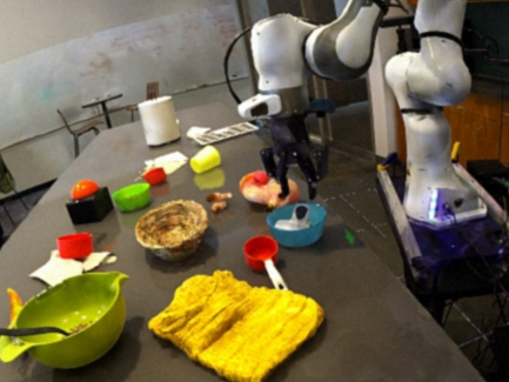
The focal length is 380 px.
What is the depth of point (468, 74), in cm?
62.2
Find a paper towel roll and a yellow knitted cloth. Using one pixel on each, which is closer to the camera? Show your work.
Paper towel roll: at (155, 127), depth: about 177.3 cm
Yellow knitted cloth: at (260, 329), depth: about 52.3 cm
Compare the depths: 52.3 < 177.3
Closer to the camera: yellow knitted cloth
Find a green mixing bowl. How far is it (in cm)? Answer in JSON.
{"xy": [81, 306], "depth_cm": 64.9}
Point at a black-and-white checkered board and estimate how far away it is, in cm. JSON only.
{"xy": [207, 136], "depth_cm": 170.6}
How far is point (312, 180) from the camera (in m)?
0.71
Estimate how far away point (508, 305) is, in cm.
158.7
